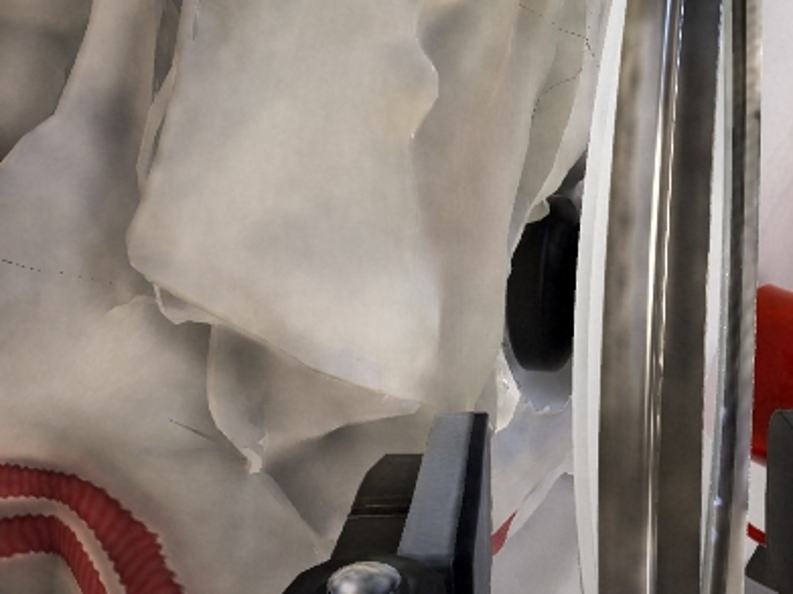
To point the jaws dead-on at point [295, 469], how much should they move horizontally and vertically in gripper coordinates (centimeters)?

5 centimeters left; 2 centimeters down.

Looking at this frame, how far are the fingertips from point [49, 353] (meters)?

0.08 meters.

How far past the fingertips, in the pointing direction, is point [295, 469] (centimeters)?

5 centimeters.

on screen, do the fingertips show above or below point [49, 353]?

Below.

